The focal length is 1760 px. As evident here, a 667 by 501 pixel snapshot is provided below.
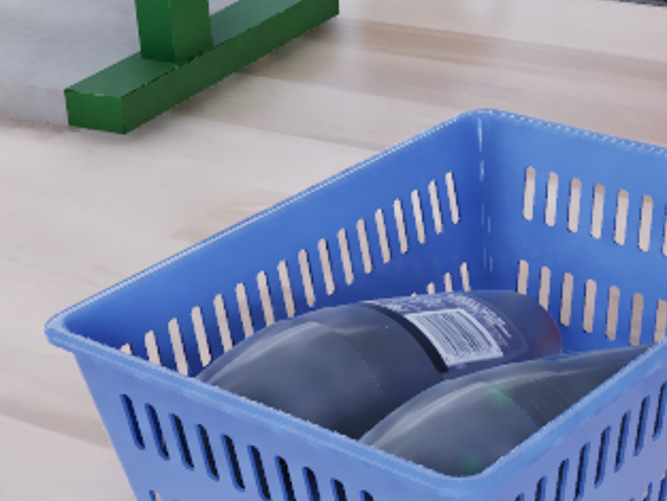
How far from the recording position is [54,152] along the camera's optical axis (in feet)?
2.032

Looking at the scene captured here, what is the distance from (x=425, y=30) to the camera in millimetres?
718

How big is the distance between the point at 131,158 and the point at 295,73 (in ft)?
0.318

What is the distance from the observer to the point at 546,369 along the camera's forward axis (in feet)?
1.164

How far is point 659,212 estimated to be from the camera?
1.401ft

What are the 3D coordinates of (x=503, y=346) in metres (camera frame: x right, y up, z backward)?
(0.040, -0.023, -0.412)

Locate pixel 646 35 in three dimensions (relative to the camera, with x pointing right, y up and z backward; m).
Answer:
(0.125, 0.086, -0.695)

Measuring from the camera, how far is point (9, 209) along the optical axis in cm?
57.5

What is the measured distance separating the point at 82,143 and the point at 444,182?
0.212m

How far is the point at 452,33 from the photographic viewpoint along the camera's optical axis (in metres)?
0.713

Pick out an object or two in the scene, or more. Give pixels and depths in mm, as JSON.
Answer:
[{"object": "rig", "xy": [150, 58], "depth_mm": 653}]

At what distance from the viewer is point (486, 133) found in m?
0.457

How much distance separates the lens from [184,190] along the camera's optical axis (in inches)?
22.81
